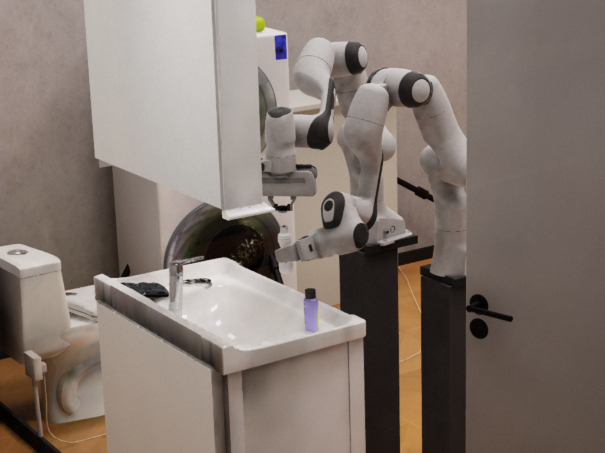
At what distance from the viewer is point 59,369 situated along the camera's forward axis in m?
5.202

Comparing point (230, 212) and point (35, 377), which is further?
point (35, 377)

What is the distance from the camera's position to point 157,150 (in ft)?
12.391

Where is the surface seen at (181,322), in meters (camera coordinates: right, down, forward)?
(-0.340, 0.268, 3.886)

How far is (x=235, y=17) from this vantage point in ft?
11.244

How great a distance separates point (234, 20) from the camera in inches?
134.96

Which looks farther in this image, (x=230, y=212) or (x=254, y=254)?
(x=254, y=254)

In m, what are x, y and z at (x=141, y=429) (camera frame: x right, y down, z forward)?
(-0.486, 0.614, 4.195)

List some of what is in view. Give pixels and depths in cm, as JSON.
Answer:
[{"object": "tap", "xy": [175, 267], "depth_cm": 399.9}, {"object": "purple bottle", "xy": [309, 323], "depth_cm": 396.9}]

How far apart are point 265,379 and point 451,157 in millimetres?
866

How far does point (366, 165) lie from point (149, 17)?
77.0 cm

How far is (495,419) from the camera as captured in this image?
3.641 metres

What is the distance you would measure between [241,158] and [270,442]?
84.8 centimetres

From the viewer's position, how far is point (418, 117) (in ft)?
13.347

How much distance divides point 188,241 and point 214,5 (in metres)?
2.272

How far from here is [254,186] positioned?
3.566 metres

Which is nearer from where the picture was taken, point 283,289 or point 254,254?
point 283,289

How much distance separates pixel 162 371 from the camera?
3.999 m
